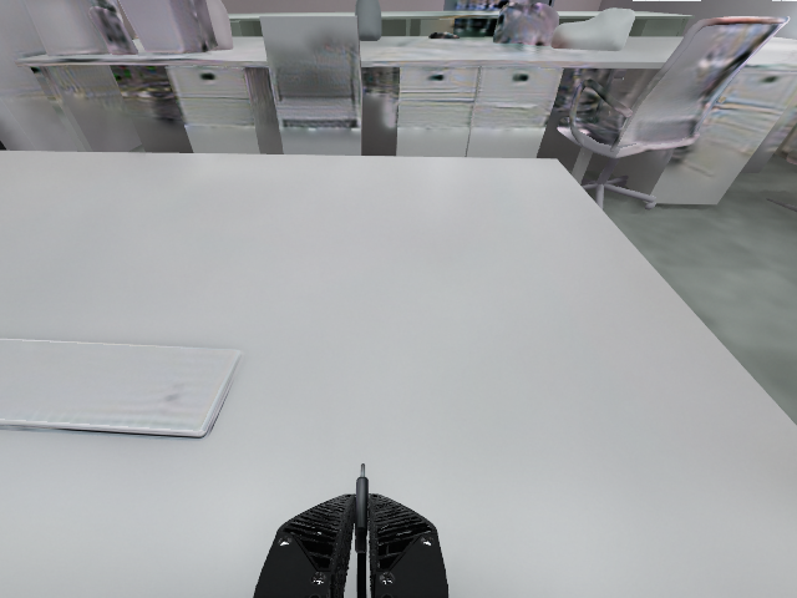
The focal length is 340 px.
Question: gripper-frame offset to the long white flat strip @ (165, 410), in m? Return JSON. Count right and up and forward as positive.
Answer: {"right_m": -0.160, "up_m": 0.025, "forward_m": 0.087}

